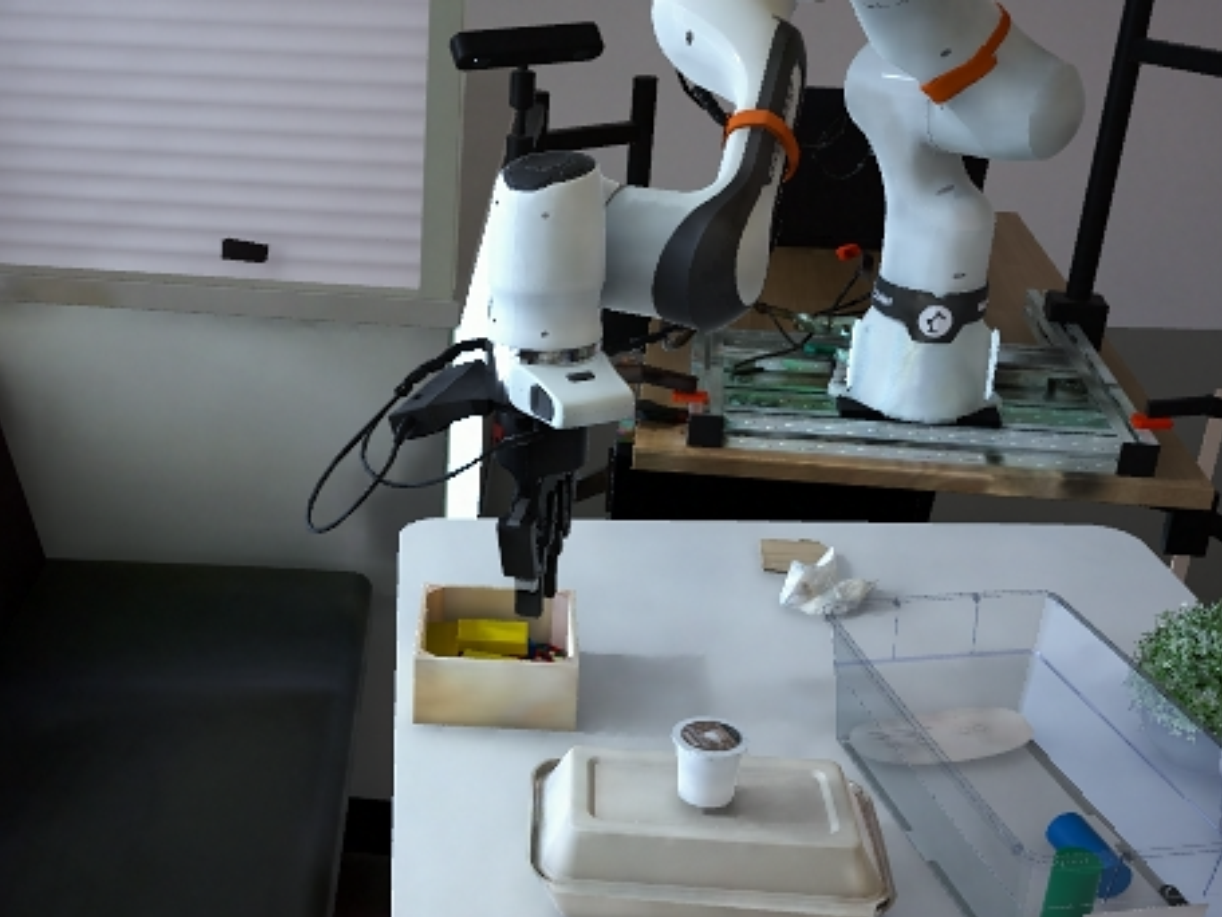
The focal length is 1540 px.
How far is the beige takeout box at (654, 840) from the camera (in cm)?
102.5
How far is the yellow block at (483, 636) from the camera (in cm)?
131.7
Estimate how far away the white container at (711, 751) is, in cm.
102.1
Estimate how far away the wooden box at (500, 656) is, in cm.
123.4
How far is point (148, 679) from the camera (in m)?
1.810
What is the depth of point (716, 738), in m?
1.017
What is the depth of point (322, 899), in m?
1.476
